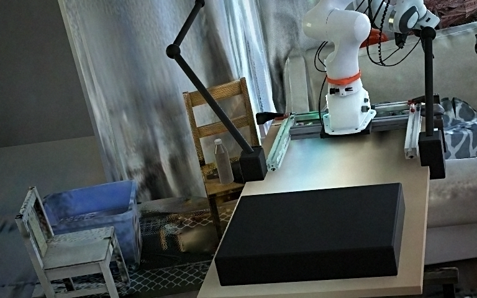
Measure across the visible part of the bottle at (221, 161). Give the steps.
Physical size ≈ 20.7 cm
Edges: (217, 139), (227, 184)
Apparent size = √((227 - 217)² + (184 - 139)²) = 46 px
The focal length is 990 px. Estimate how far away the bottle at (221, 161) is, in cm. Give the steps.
Depth = focal length × physical size / apparent size = 990 × 20.7 / 46 = 445.5 cm
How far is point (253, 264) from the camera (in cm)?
261.9
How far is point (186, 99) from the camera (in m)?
4.401
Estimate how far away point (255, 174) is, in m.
3.224
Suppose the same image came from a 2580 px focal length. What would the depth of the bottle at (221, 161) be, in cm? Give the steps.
Depth = focal length × physical size / apparent size = 2580 × 20.7 / 46 = 1161.0 cm
